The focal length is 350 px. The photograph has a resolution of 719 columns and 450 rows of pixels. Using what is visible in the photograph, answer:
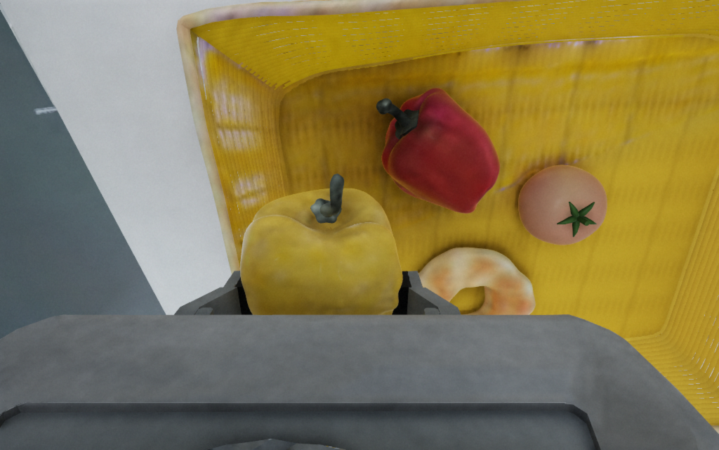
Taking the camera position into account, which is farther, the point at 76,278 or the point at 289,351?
the point at 76,278

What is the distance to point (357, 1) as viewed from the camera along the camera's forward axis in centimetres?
17.7

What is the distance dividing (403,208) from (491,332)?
181mm

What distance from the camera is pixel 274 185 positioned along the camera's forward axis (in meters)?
0.269

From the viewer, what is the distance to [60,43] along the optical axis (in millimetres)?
252

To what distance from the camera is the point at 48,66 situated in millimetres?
259

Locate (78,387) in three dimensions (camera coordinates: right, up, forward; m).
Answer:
(-0.075, -0.043, 0.094)

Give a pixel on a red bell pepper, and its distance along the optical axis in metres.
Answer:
[459,148], 0.207 metres

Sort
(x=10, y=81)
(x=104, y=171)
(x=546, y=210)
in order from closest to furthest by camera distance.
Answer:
(x=546, y=210) → (x=104, y=171) → (x=10, y=81)

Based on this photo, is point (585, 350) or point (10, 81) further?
point (10, 81)

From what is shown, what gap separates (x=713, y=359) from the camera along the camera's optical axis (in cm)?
30.1

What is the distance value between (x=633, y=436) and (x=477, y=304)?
252 mm

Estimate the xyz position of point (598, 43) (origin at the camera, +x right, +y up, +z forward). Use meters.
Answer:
(0.162, 0.123, 0.239)

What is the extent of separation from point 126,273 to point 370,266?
1352 millimetres

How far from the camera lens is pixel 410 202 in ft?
0.937

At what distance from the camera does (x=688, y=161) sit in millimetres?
270

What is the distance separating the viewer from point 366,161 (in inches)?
10.72

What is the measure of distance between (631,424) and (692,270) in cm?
31.4
